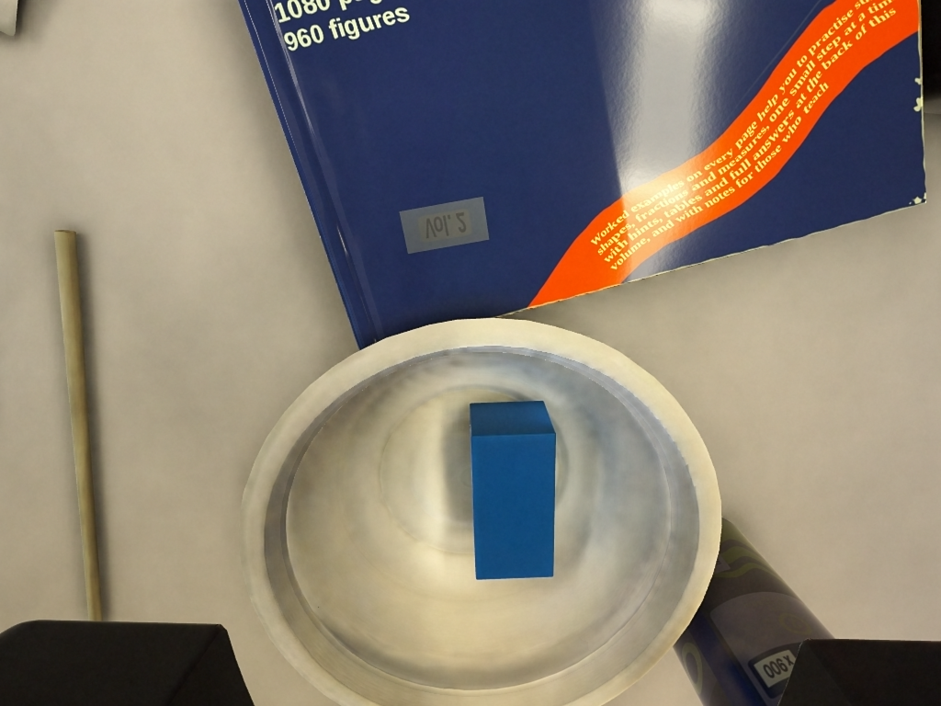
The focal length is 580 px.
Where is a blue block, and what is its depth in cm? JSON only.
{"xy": [517, 447], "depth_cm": 20.2}
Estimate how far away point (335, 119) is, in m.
0.163
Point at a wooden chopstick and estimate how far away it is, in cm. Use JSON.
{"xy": [91, 553], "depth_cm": 24.0}
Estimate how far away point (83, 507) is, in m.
0.234
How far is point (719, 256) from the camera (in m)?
0.178
